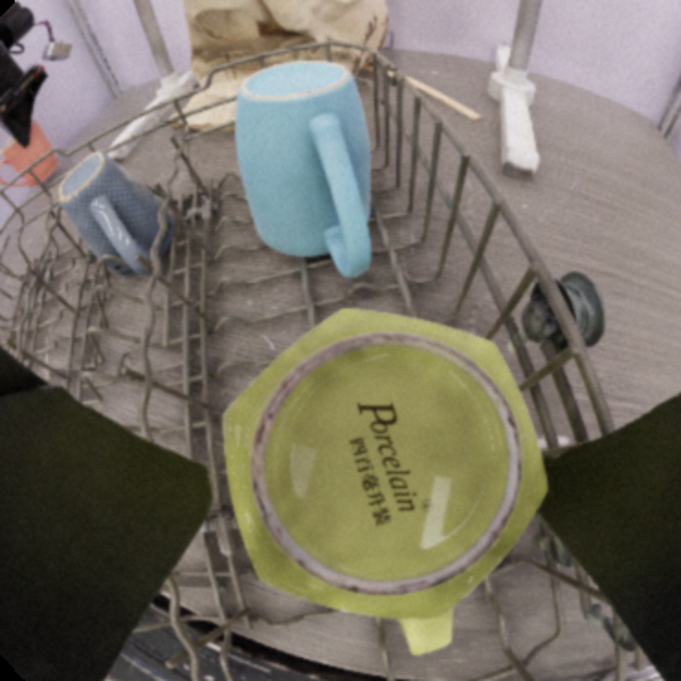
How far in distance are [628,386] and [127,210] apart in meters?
0.356

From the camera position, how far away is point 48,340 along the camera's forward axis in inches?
8.96

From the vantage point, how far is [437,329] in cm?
6.1

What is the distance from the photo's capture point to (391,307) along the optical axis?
0.197m

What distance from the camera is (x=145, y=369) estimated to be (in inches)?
4.88

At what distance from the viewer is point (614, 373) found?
16.1cm

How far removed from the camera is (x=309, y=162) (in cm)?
14.4

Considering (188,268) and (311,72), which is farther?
(188,268)

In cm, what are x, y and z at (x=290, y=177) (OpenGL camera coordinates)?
(-2.6, 8.1, -15.0)

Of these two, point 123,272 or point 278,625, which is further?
point 123,272

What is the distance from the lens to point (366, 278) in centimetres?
20.8

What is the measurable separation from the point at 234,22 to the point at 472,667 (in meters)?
0.495

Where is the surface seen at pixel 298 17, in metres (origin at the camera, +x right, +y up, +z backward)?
(-0.043, 0.285, -0.191)

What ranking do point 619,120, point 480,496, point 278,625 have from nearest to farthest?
point 480,496
point 278,625
point 619,120

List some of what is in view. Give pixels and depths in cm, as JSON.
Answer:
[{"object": "grey wire dish rack", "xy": [573, 311], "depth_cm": 8.8}, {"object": "yellow green cup", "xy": [338, 511], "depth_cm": 4.9}, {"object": "white bar", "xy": [524, 164], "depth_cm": 21.5}, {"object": "light blue cup", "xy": [303, 133], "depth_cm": 13.1}]

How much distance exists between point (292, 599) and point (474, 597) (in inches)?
3.78

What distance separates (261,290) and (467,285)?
0.427 feet

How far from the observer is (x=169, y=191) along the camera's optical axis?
0.171m
